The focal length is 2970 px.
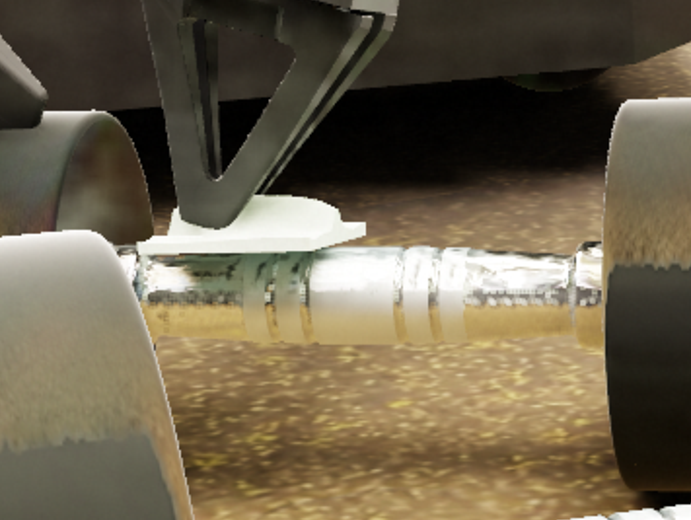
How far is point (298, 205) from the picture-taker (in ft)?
2.839

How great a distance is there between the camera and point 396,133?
1.231 meters

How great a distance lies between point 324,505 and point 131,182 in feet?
0.412

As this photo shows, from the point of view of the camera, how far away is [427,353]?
3.176 feet

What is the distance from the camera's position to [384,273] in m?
0.852

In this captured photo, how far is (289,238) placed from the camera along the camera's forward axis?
0.832 metres

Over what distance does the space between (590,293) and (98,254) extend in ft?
1.056

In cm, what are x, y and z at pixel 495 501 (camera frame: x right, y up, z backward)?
(4.2, -6.8, -84.5)

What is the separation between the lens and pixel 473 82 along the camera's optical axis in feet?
4.276

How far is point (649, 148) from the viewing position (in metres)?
0.810

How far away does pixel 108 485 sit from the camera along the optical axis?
19.31 inches

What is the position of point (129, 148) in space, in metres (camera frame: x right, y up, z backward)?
(-0.066, 0.034, -0.906)

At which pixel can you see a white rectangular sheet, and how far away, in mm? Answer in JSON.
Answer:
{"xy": [271, 217], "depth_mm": 865}

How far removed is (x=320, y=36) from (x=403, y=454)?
0.131m

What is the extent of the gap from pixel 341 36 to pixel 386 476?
5.13 inches
